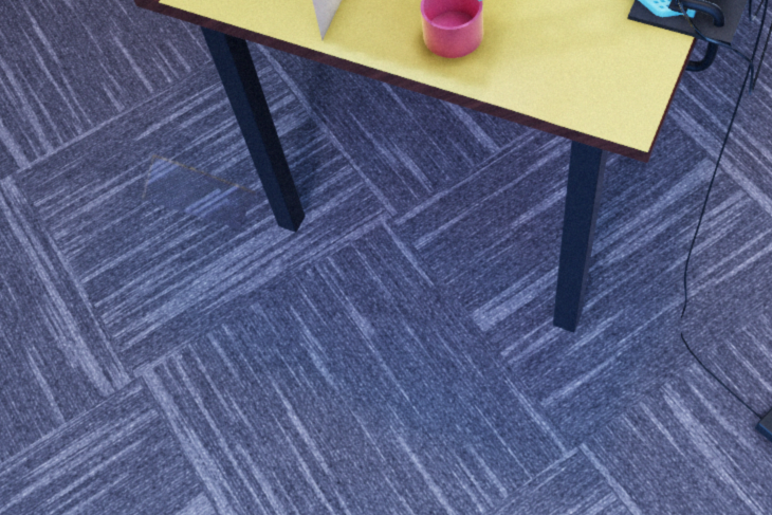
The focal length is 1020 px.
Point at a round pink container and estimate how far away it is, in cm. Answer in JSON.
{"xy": [442, 20], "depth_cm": 136.9}
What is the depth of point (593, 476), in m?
1.809
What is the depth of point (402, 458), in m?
1.859
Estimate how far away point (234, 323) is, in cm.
202.2
